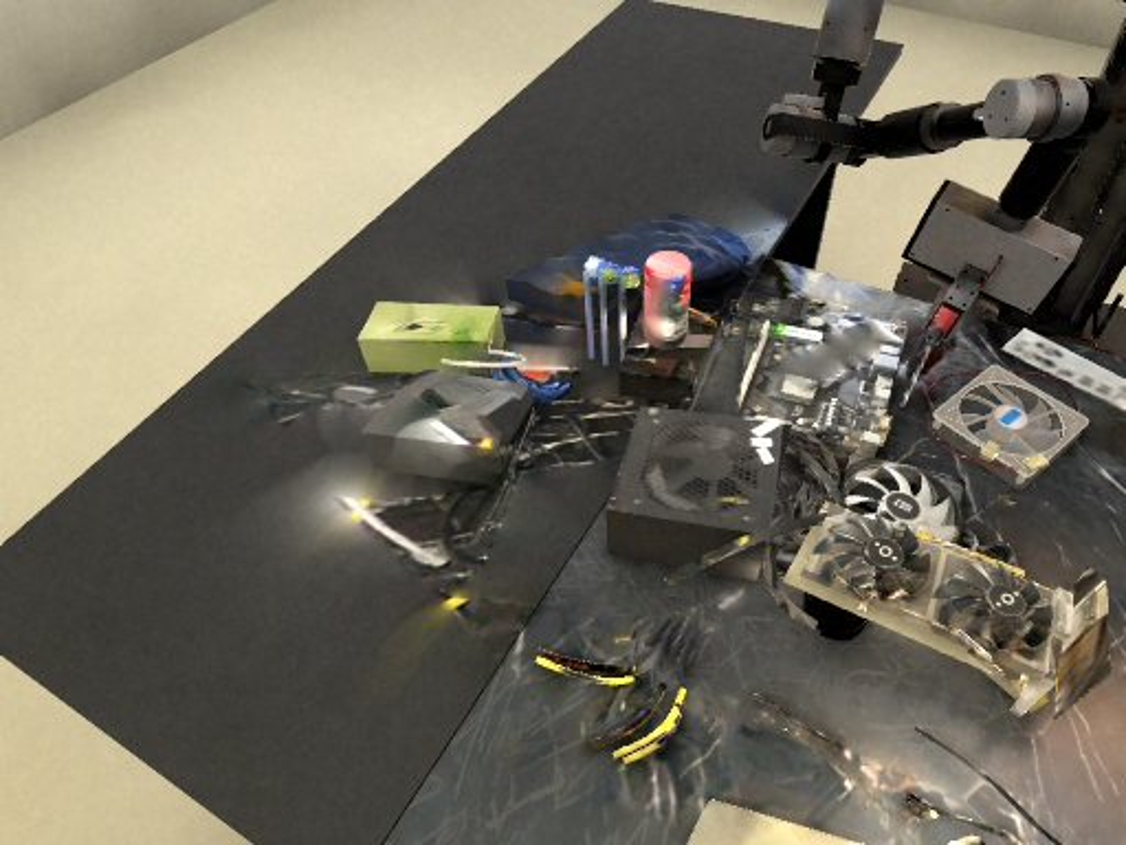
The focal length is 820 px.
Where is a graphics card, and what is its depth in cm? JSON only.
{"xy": [1001, 621], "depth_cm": 70.4}
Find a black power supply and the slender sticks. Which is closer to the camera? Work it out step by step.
Black power supply: pixel (715, 469), depth ~ 82.9 cm
Slender sticks: pixel (632, 276), depth ~ 92.3 cm
Compare the depths: 82.9 < 92.3
Closer: black power supply
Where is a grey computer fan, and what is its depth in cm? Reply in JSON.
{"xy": [1039, 439], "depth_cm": 91.4}
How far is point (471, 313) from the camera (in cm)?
104.6
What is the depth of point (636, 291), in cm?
109.9
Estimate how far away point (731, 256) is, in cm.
114.9
